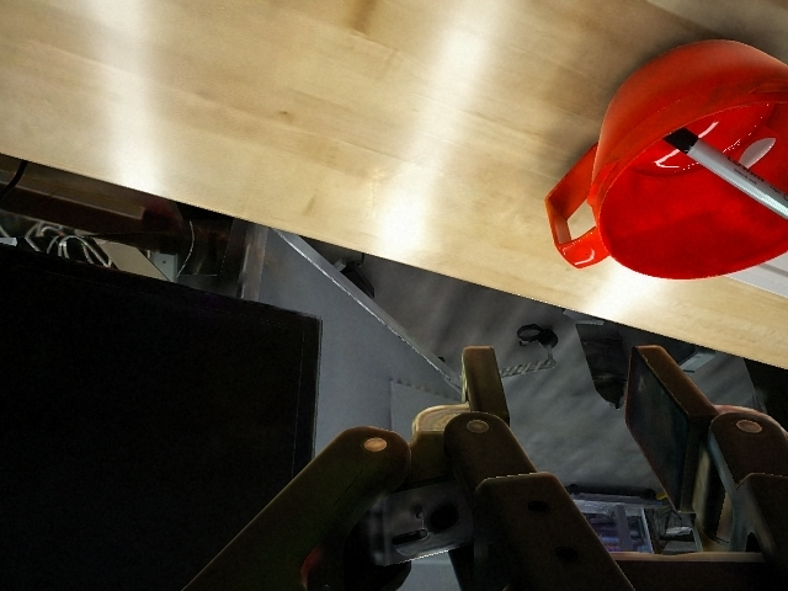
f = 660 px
### In the image from the wrist camera, what shift lines the gripper up on the gray marker located at (766, 193)? Report lengths in inches. Round it.
6 inches right and 0 inches up

### Across and up/down, how far is the surface at (138, 140) from where the TCP is pointing? Report lengths in inches. Round it.
9 inches left and 1 inch up

### can u tell if the surface at (245, 26) is left or right of gripper
left

### Does the surface at (541, 99) lie closer than 20 inches to the tips of the claw? (yes/no)
yes

